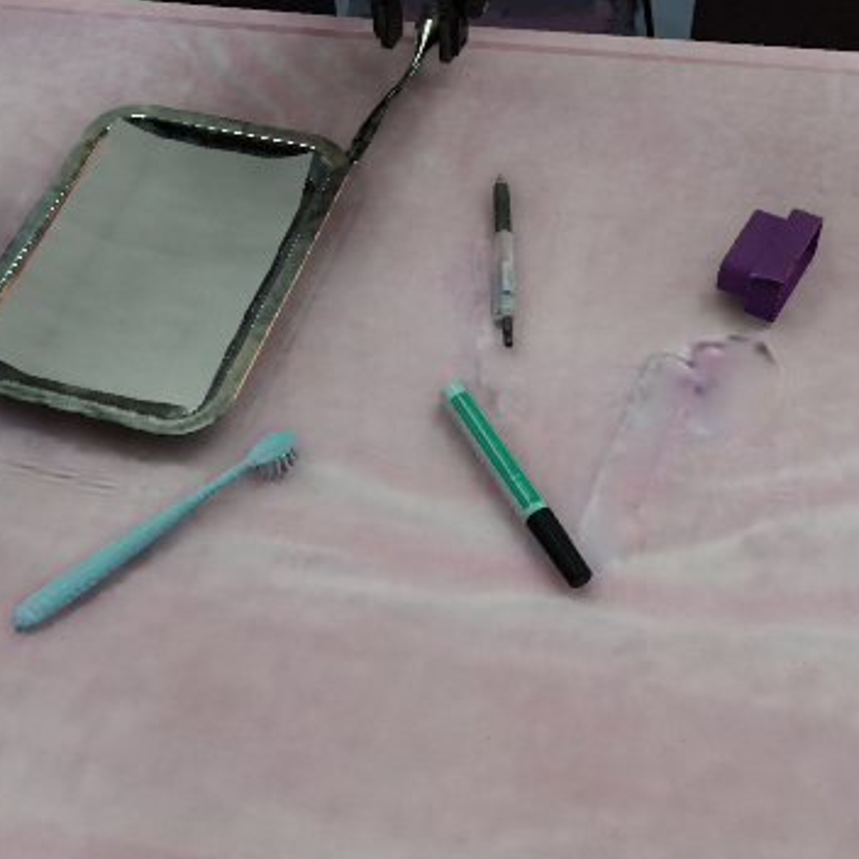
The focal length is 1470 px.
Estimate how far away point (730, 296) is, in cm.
87.0
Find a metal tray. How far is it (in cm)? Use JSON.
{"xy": [223, 389], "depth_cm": 84.3}
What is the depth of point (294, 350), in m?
0.879
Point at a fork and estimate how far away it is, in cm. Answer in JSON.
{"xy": [369, 128], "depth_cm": 98.3}
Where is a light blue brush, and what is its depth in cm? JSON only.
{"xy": [37, 611], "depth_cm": 77.9}
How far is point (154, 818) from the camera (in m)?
0.709
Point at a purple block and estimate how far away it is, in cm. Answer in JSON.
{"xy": [772, 259], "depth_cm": 84.1}
